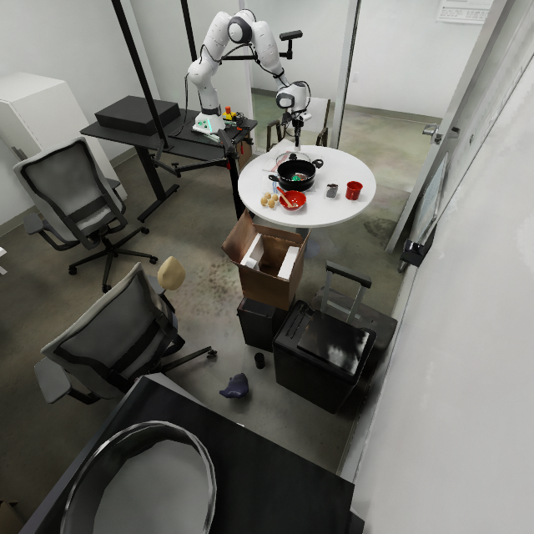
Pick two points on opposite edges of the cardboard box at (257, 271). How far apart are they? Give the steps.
Physical size ~ 40.1 cm
Opposite edges: (250, 298), (271, 227)
Size in pixels = sqrt((271 - 250)**2 + (298 - 227)**2) = 74 px
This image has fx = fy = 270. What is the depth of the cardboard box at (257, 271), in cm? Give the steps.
Depth = focal length * physical size / size in pixels = 270 * 40.1 / 74 = 146.3 cm
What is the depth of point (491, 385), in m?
0.390
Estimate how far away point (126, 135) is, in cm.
192.5
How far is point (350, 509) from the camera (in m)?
0.598
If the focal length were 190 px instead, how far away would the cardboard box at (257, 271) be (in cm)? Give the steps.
Depth = focal length * physical size / size in pixels = 190 * 40.1 / 74 = 103.0 cm
